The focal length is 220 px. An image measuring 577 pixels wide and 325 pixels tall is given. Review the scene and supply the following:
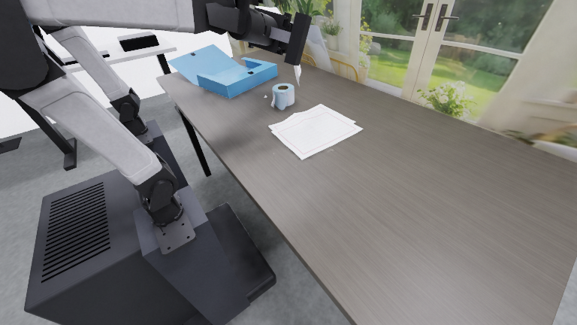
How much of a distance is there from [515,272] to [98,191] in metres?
1.068

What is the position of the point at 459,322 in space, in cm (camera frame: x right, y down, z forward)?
(26.4, 24.7, 34.6)

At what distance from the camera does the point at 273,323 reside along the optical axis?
0.975 metres

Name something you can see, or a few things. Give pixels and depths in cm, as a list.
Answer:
- blue file box (205,71): 119.8 cm
- light blue label roll (282,91): 86.2 cm
- white document sheet (311,136): 72.4 cm

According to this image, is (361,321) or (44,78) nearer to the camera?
(44,78)

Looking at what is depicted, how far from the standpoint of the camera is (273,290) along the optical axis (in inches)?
42.36

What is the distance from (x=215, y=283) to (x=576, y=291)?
1568 mm

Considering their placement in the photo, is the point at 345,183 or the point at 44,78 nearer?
the point at 44,78

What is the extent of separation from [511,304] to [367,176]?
333mm

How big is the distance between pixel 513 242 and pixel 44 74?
788mm

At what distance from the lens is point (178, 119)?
2361mm

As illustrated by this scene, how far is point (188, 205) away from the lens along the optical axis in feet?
1.794

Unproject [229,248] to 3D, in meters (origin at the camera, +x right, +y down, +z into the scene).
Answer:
(-0.289, 0.421, 1.096)

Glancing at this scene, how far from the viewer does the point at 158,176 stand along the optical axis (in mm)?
426

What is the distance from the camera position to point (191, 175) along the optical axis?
1703mm

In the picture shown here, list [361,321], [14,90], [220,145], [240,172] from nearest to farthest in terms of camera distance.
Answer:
[14,90]
[361,321]
[240,172]
[220,145]

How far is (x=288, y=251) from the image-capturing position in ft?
3.988

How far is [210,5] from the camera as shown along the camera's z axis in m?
0.342
